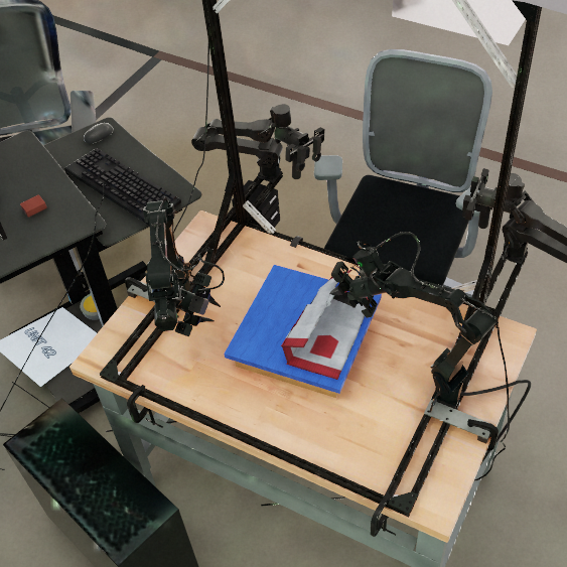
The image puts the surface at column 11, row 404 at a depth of 3.5m.
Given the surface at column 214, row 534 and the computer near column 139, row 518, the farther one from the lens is the surface at column 214, row 534.
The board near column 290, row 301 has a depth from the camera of 2.5m.
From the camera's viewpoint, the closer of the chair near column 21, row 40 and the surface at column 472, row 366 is the surface at column 472, row 366.
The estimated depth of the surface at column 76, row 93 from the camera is 3.4m.
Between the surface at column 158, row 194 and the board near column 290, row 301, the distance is 0.7m.
